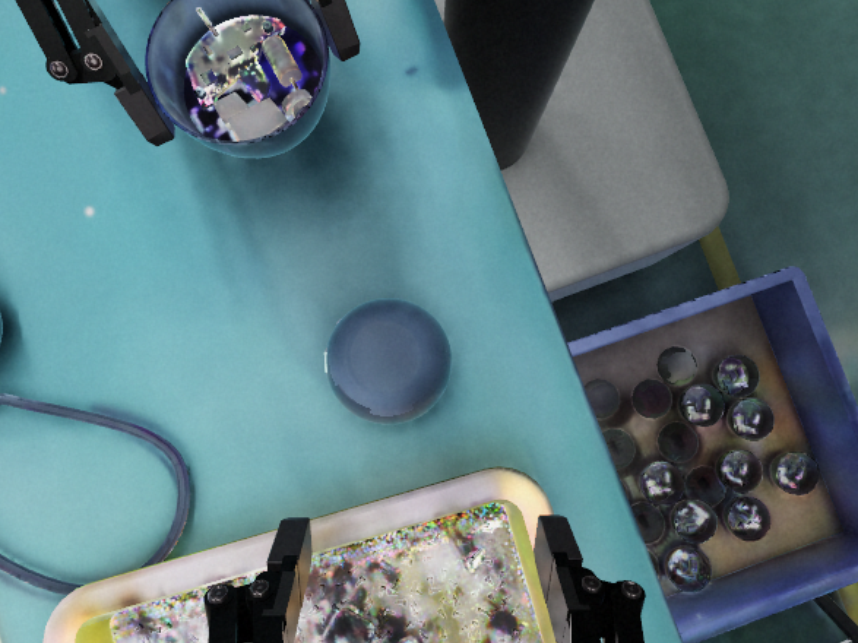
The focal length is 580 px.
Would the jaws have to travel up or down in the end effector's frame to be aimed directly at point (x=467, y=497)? down
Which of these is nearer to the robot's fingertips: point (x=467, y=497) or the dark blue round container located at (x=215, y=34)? point (x=467, y=497)
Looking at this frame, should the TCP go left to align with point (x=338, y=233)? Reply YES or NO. YES
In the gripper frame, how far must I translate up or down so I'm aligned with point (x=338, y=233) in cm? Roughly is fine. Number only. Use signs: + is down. -6
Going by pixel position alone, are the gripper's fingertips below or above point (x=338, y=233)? below
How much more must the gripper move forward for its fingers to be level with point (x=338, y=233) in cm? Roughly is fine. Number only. 15
